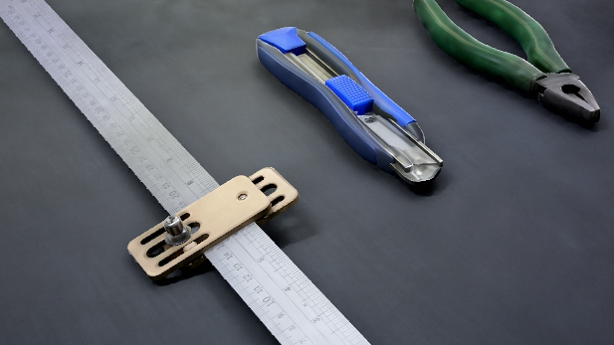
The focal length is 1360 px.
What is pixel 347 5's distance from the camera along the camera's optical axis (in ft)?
2.76

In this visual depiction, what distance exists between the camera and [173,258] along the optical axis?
624 mm

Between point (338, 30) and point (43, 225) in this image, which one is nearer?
point (43, 225)

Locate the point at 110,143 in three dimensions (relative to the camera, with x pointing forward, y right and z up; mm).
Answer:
(707, -102, 15)

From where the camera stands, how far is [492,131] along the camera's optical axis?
0.71 meters

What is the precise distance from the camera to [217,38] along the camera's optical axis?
0.81m

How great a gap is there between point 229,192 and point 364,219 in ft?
0.22

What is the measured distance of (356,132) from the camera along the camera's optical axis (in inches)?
27.06

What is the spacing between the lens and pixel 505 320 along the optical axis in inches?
22.93

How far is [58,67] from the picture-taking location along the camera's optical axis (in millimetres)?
781

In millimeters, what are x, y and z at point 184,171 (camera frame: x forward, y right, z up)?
(670, -60, 0)

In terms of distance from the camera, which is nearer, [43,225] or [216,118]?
[43,225]

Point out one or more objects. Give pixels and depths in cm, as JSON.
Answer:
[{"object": "blue utility knife", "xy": [356, 106], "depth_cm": 70.9}, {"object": "green handled pliers", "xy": [576, 103], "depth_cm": 70.4}]

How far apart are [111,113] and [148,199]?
0.07 metres

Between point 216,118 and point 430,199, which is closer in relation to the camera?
point 430,199

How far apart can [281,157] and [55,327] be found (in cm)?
16.2

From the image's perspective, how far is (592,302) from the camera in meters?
0.59

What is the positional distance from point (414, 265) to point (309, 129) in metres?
0.13
